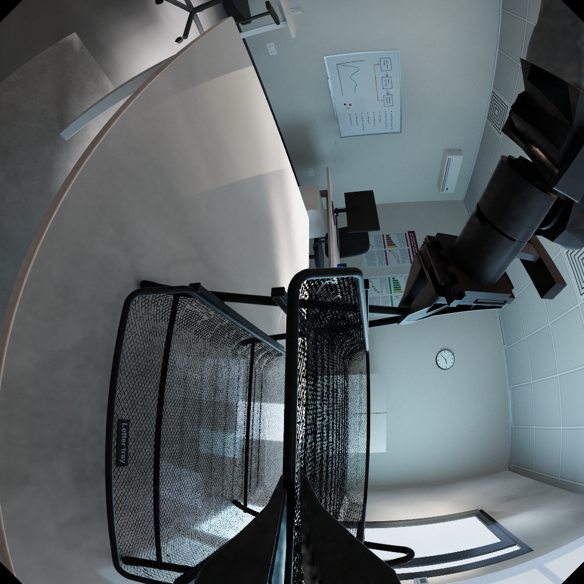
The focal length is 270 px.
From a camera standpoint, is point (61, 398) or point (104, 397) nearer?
point (61, 398)

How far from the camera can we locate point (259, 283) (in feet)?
1.934

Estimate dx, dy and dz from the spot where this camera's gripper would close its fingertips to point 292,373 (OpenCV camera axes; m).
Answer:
(-0.001, -0.058, 0.006)

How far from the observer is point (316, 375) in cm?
17.2

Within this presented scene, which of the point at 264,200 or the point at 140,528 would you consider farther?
the point at 264,200

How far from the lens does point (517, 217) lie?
150 mm

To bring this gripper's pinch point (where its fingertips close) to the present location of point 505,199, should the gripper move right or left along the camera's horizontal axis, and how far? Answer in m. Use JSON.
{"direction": "right", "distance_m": 0.157}

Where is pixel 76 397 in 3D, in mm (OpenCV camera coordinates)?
(-173, 85, 160)

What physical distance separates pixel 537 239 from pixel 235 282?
459mm

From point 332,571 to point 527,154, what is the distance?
10.03 inches

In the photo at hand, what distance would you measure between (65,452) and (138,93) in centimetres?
37.1

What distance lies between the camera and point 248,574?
0.152 ft

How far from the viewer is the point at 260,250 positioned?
609mm

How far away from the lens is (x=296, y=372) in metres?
0.120

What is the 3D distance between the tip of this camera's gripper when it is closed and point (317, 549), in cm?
5.7

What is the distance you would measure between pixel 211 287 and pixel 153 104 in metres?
0.272

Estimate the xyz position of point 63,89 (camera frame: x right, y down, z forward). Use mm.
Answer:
(-893, -789, 584)

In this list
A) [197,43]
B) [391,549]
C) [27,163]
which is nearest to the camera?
[391,549]

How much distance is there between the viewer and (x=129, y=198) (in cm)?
23.5

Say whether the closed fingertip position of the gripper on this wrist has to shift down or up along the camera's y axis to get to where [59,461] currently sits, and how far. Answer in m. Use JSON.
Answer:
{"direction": "down", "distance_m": 0.035}

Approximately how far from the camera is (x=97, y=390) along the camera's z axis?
183 millimetres

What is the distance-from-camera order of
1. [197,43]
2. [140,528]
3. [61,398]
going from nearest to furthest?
[61,398] < [140,528] < [197,43]

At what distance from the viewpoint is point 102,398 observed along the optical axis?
187 mm

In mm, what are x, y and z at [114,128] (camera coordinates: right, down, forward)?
(-180, -166, 202)

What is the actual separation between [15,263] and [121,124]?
2.477 feet

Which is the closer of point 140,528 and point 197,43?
point 140,528

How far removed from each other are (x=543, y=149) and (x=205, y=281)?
0.407 metres
